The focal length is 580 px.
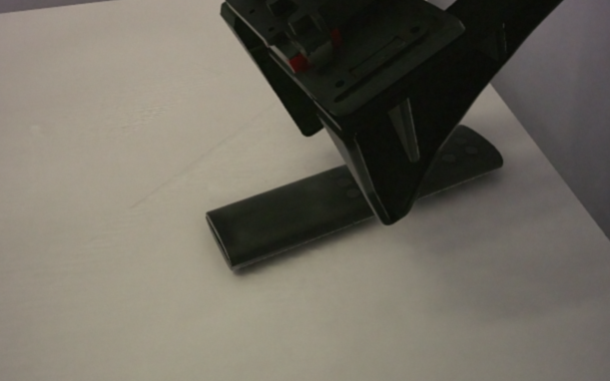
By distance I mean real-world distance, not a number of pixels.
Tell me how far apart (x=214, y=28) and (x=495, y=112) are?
10.44 inches

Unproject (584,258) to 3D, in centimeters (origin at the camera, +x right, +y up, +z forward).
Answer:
(12.4, -3.0, 25.4)

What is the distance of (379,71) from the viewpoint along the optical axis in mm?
184

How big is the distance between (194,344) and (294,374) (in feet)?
0.15

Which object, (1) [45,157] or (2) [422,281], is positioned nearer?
(2) [422,281]

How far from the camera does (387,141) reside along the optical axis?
0.22m

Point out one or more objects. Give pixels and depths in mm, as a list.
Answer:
- black remote control (241,226): 270 mm

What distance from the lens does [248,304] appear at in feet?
0.82

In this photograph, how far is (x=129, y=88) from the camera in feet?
1.40

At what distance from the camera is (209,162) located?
1.119 ft

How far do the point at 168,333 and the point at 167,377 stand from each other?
0.071ft

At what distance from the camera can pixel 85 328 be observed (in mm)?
249

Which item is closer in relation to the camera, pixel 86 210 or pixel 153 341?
pixel 153 341

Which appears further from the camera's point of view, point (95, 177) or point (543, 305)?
point (95, 177)

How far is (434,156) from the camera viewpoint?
0.763 feet

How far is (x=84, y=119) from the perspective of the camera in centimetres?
39.6

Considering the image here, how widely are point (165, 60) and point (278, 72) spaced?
20.7cm

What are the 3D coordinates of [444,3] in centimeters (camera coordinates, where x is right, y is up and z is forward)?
(14.3, 19.1, 58.7)
